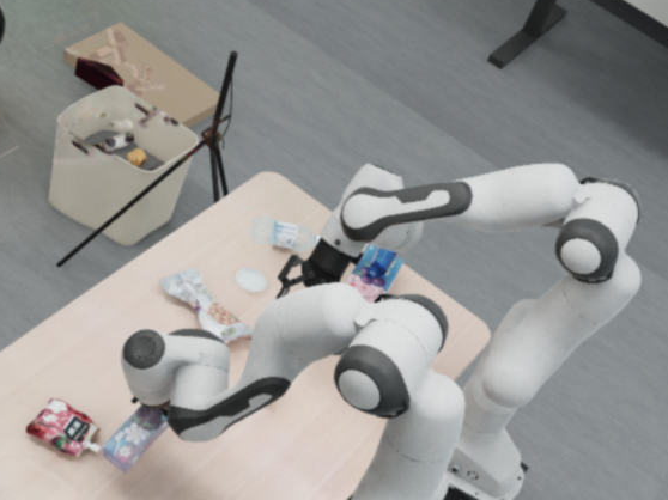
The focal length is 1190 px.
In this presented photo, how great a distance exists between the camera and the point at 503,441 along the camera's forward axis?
94.85 inches

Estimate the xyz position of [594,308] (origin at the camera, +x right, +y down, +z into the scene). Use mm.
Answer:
(451, 101, 2083)

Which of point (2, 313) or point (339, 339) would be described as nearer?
point (339, 339)

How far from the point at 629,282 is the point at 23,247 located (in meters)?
2.01

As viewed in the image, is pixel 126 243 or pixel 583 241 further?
pixel 126 243

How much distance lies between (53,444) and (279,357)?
2.081 feet

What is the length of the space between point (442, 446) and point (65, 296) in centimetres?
191.5

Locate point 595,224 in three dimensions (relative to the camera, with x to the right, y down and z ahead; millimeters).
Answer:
(428, -41, 1977)

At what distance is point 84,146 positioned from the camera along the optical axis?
3414 millimetres

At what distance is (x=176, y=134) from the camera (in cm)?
361.0

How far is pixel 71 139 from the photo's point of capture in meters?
3.42

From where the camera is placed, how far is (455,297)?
3.91m

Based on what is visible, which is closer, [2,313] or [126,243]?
[2,313]

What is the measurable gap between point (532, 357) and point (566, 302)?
126 mm

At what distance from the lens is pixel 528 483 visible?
3448 millimetres

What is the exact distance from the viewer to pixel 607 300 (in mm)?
2070

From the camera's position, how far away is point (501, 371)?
2168 millimetres
